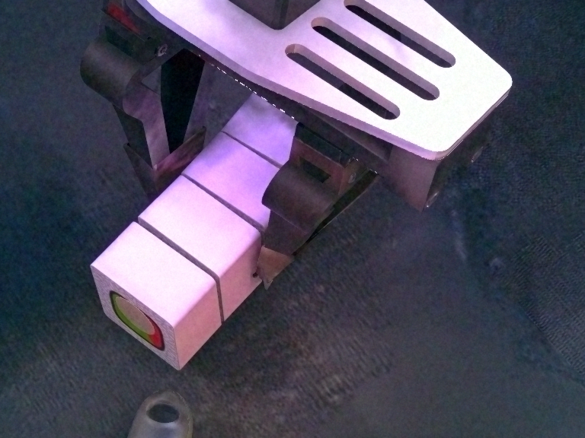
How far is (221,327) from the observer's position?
1.786 ft

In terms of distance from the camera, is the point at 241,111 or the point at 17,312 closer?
the point at 241,111

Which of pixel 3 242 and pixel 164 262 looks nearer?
pixel 164 262

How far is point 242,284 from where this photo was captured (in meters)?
0.505

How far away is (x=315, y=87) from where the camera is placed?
1.339ft

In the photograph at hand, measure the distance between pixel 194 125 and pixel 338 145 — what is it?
94 mm

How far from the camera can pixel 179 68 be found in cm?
49.5

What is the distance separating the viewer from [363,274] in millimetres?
552

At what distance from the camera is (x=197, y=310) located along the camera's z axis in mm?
483

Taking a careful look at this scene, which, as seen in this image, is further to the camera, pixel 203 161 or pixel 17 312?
pixel 17 312

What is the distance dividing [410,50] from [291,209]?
6.0cm

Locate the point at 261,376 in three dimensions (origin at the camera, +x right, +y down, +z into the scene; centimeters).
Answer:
(-1.1, 5.8, 53.5)

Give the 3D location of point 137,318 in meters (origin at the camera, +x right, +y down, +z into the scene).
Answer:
(-0.053, 0.034, 0.492)

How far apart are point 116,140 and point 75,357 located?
0.095 m

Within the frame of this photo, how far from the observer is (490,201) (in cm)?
56.5

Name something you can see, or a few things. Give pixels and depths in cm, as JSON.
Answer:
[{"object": "pan", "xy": [174, 402], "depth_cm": 49.0}]

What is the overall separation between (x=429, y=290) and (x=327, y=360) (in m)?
0.048

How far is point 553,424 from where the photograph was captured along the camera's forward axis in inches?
20.52
